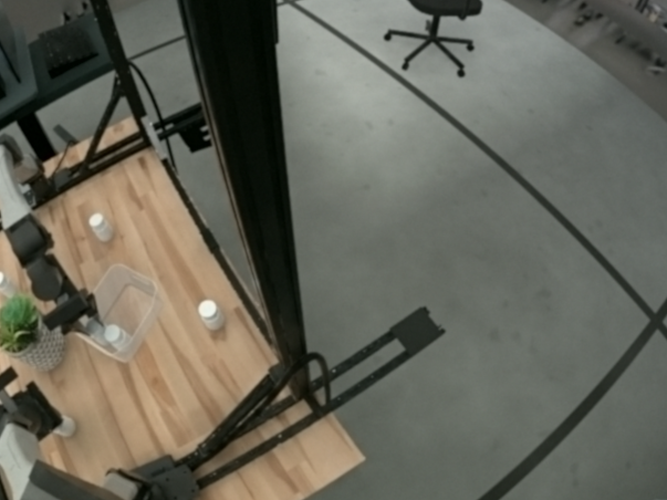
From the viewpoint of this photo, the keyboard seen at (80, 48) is 1.42 metres away.
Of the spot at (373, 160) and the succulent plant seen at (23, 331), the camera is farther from the spot at (373, 160).
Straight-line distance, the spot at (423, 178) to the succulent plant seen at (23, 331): 1.84 metres.
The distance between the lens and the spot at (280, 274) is 0.39 metres.
